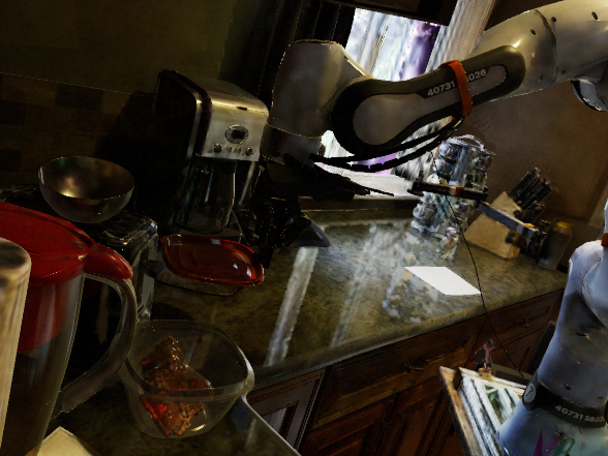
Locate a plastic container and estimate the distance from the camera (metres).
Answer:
[217, 264], 0.832 metres

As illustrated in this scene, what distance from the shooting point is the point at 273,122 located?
0.780 metres

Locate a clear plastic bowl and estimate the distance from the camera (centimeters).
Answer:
(229, 365), 72.4 centimeters

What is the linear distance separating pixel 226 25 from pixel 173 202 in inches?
18.53

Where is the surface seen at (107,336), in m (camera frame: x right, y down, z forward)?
(-0.261, 0.144, 0.711)

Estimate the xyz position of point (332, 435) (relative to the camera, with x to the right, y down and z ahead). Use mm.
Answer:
(60, 440, 1150)

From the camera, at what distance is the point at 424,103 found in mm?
695

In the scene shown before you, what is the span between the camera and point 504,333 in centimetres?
170.4

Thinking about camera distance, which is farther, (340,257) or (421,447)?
(421,447)

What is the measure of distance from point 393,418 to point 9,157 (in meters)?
1.048

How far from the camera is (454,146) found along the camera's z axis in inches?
75.17

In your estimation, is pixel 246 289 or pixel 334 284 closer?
pixel 246 289

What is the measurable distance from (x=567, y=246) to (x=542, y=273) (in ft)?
0.594

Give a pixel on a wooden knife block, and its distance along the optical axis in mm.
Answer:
(510, 201), 1912 mm

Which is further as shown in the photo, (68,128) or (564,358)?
(68,128)

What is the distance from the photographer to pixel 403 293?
4.405ft

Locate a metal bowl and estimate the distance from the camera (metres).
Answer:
(58, 185), 0.743 metres

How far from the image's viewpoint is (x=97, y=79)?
3.730ft

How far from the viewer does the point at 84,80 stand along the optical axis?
44.01 inches

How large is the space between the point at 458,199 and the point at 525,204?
22.4 centimetres

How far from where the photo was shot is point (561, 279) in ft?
6.229
